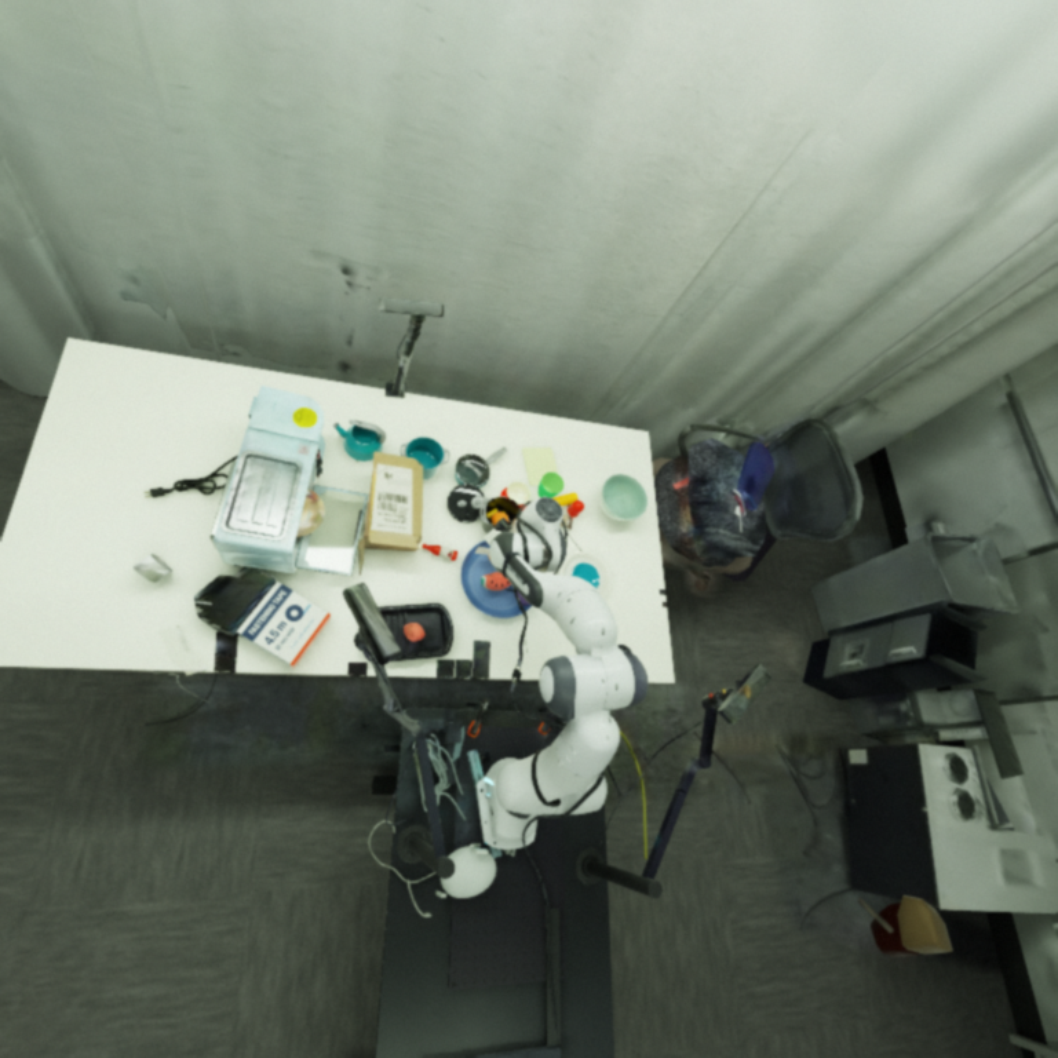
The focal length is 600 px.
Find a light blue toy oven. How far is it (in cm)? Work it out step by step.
Pixel: (274, 416)
Opposite edges: (277, 571), (313, 399)
Size in pixels = sqrt((313 - 277)^2 + (571 - 399)^2) = 176 px
True size: about 47.1 cm
Depth = focal length * true size / size in pixels = 600 * 47.1 / 176 = 160.6 cm
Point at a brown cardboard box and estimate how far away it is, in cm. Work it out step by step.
Pixel: (389, 473)
Opposite edges: (366, 513), (422, 517)
Size in pixels = sqrt((422 - 366)^2 + (517 - 513)^2) = 56 px
True size: about 15.4 cm
Depth = focal length * true size / size in pixels = 600 * 15.4 / 56 = 165.0 cm
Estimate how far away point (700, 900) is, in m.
2.432
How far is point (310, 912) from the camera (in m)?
2.019
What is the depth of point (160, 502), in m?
1.609
